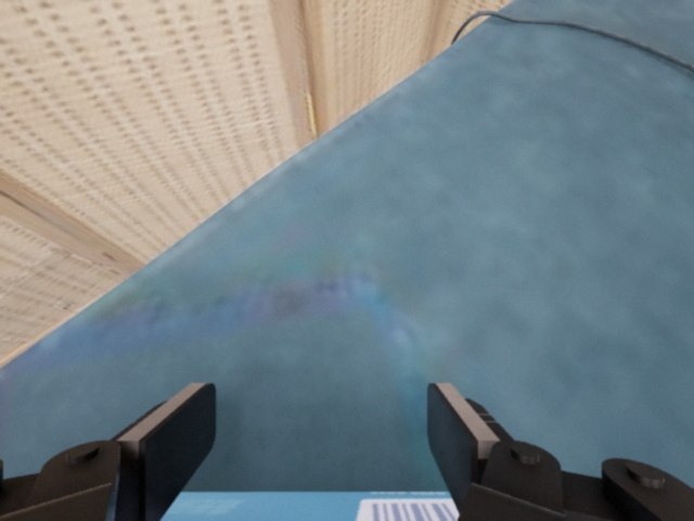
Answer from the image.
<question>Up-down offset from the TCP line to the mouse cable at [683, 65], per the wrist camera? Round it.</question>
<answer>0.17m up.</answer>
<question>Looking down the gripper's axis, how far ahead of the tips is the mouse cable at [683, 65]? Round it.</question>
<answer>Roughly 0.08m ahead of the tips.</answer>
<question>Compute the lateral displacement of the mouse cable at [683, 65] from the center of the fingertips. Round it.</question>
<answer>Looks like 0.21m right.</answer>
